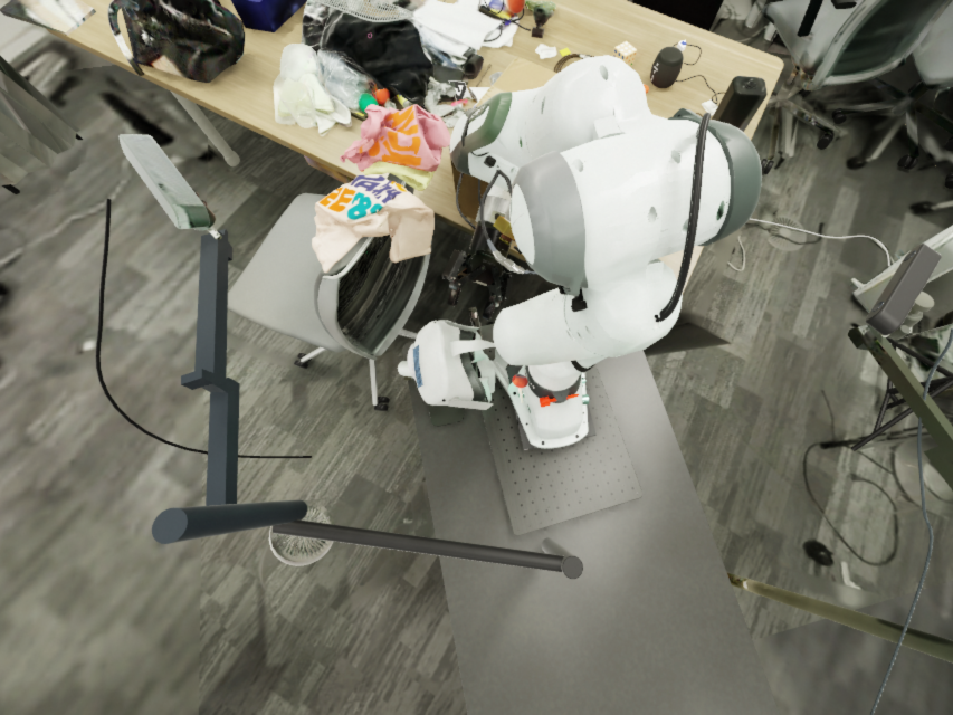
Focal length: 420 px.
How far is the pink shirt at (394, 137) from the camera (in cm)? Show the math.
Actual span ≈ 11.3 cm
Edges: (394, 109), (394, 164)
Apparent span = 164 − 109 = 55 px
Distance = focal length × actual span / apparent span = 420 × 11.3 / 55 = 86.3 cm
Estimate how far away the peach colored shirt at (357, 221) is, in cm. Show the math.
Actual span ≈ 23.9 cm
Edges: (316, 227), (433, 211)
Apparent span = √((433 − 316)² + (227 − 211)²) = 118 px
Distance = focal length × actual span / apparent span = 420 × 23.9 / 118 = 85.1 cm
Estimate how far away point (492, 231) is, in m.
0.768
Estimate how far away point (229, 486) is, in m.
0.529
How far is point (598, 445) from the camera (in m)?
0.988
